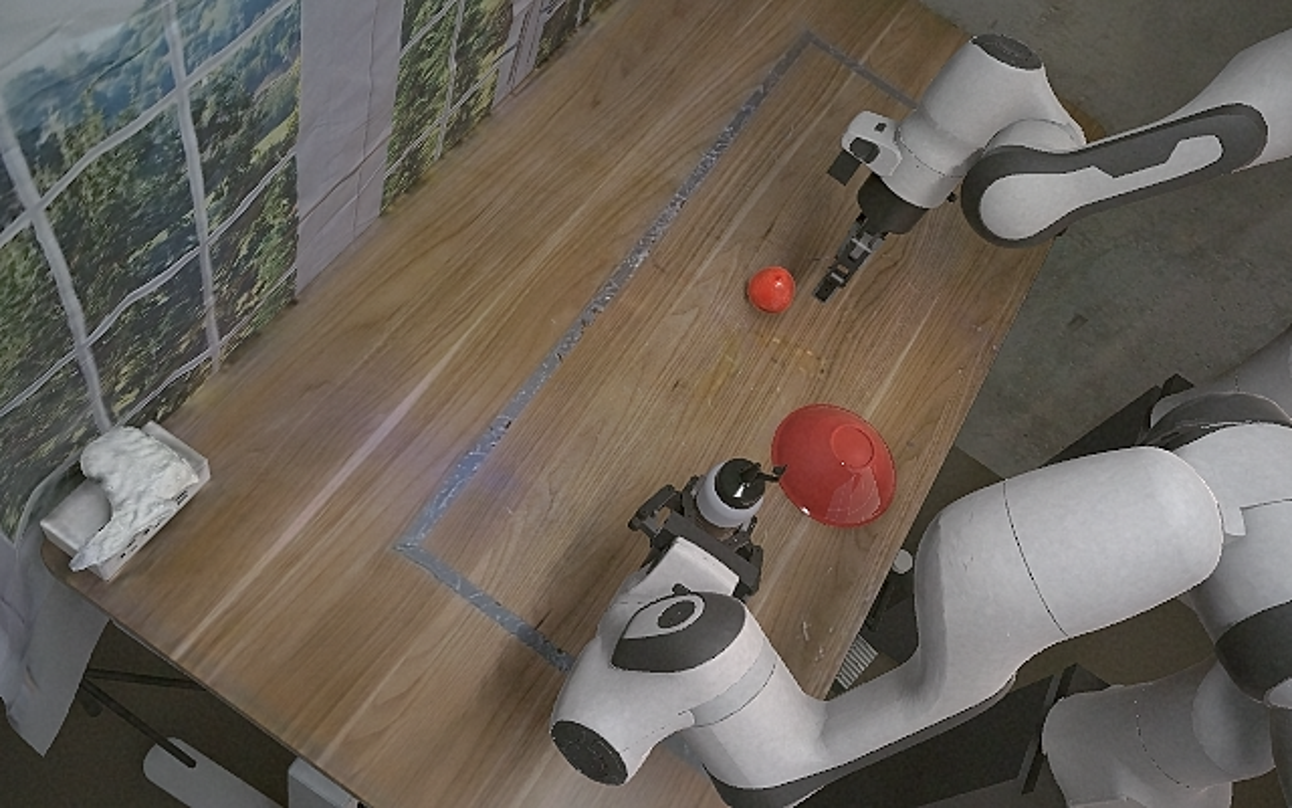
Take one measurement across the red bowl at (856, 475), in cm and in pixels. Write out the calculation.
Physical size ≈ 16.4 cm
Edges: (785, 417), (882, 514)
Size in the image = √((882 - 785)² + (514 - 417)²) = 137 px
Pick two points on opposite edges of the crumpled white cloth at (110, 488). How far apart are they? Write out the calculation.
Physical size ≈ 9.4 cm
Edges: (84, 450), (140, 531)
Size in the image = √((140 - 84)² + (531 - 450)²) = 98 px
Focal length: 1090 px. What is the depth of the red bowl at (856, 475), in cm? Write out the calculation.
Distance from the camera = focal length · physical size / size in the image = 1090 · 16.4 / 137 = 130.5 cm
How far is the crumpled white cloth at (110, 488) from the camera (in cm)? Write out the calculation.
Distance from the camera = focal length · physical size / size in the image = 1090 · 9.4 / 98 = 104.6 cm
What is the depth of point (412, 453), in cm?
118.5
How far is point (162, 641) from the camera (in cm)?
102.7
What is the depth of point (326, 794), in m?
1.05
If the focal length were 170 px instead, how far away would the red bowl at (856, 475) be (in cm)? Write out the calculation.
Distance from the camera = focal length · physical size / size in the image = 170 · 16.4 / 137 = 20.4 cm
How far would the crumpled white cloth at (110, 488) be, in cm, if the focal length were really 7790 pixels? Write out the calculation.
Distance from the camera = focal length · physical size / size in the image = 7790 · 9.4 / 98 = 747.2 cm
